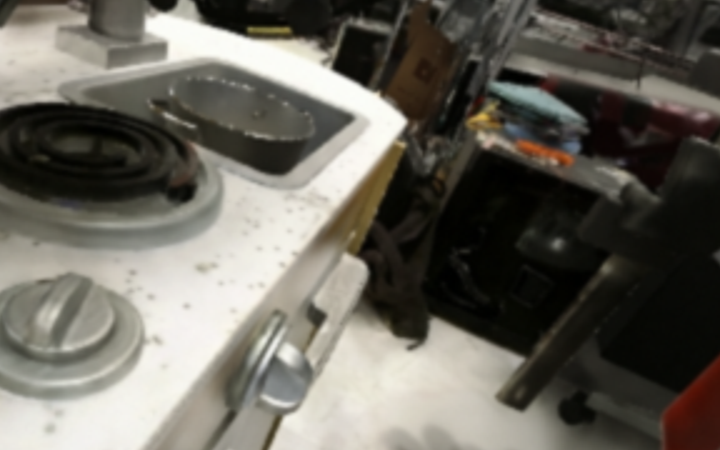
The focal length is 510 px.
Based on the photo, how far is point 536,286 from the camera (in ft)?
4.382

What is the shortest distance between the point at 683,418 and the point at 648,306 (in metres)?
1.259

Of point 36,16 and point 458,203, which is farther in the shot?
point 458,203

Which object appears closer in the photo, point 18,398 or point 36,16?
point 18,398

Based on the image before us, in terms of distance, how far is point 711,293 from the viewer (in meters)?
1.386

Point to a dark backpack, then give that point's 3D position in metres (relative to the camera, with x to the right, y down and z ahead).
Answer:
(391,258), at (0.058, 0.084, 1.206)

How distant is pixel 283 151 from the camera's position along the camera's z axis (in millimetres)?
415

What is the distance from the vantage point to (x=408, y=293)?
1237 mm

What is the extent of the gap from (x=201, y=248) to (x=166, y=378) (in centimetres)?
8.3

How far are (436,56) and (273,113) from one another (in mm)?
1234

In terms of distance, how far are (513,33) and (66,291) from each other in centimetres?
136.0

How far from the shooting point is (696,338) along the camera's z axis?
142.9cm

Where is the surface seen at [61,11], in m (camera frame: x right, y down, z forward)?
(-0.310, -0.219, 0.502)

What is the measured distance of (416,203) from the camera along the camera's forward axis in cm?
118.9

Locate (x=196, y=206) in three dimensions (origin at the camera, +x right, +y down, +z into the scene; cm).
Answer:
(-7.9, -0.9, 23.3)

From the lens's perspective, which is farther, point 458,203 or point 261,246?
point 458,203

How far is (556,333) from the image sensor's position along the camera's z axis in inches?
11.75

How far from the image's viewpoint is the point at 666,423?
30.5 centimetres
